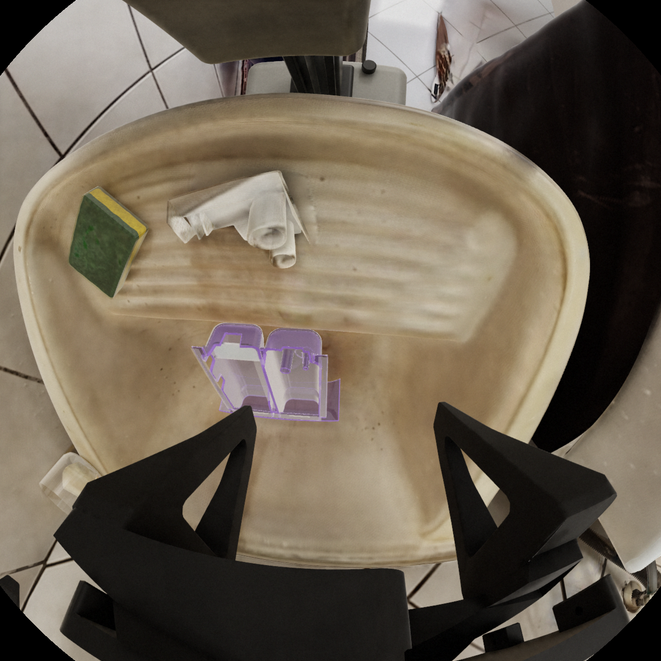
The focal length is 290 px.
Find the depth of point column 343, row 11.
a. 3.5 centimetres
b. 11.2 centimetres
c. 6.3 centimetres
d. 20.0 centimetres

b. 11.2 centimetres

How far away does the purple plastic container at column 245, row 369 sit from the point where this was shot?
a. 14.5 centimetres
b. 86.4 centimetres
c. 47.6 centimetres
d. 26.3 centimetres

c. 47.6 centimetres

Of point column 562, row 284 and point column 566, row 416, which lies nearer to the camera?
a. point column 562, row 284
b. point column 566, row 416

a. point column 562, row 284

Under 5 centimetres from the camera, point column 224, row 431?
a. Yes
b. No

b. No

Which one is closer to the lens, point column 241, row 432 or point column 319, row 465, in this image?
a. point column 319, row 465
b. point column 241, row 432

b. point column 241, row 432

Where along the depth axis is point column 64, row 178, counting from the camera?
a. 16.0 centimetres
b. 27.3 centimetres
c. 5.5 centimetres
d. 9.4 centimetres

a. 16.0 centimetres

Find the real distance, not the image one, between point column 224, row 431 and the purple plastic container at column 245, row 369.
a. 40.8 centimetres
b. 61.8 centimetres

a. 40.8 centimetres

